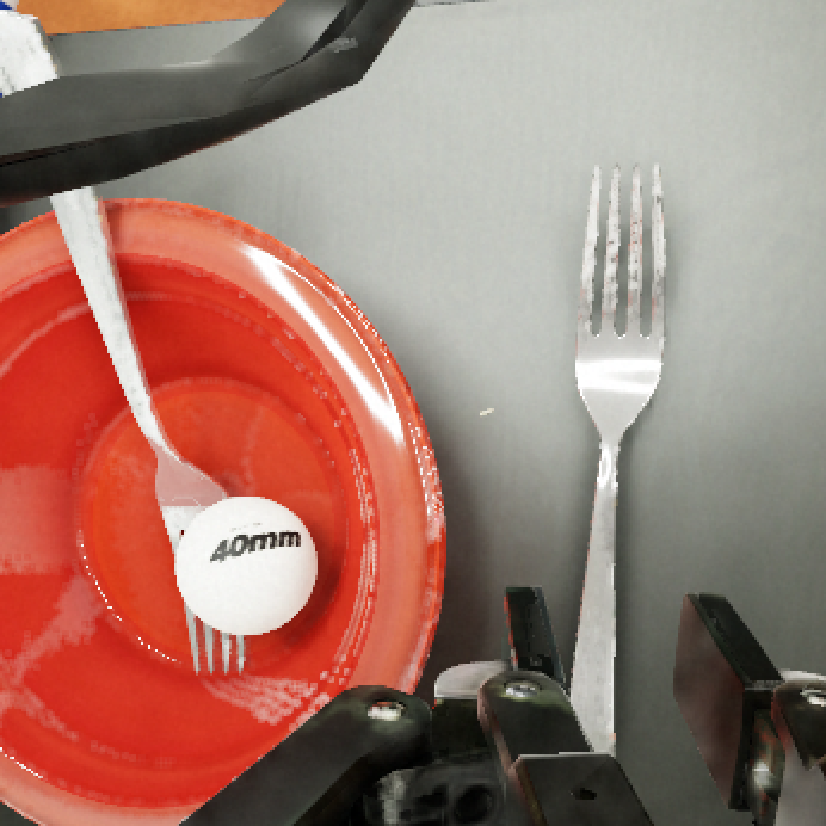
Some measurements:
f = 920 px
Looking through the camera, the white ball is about 9.7 inches away.
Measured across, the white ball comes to 1.5 inches.
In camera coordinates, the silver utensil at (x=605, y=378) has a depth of 10.3 inches.
